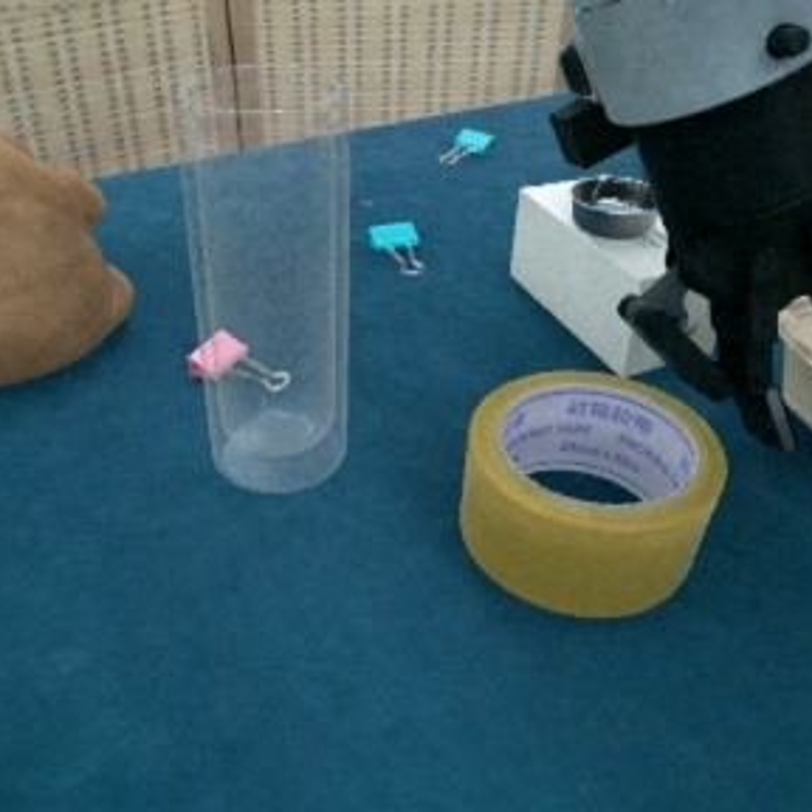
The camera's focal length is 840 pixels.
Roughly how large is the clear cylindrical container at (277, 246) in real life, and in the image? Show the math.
True span ~ 18.0 cm
Edge pixels: (262, 65), (262, 493)
Span in pixels = 493 - 65 = 428 px
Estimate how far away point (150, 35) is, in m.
1.090
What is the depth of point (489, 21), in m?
1.097
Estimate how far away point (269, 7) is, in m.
1.097
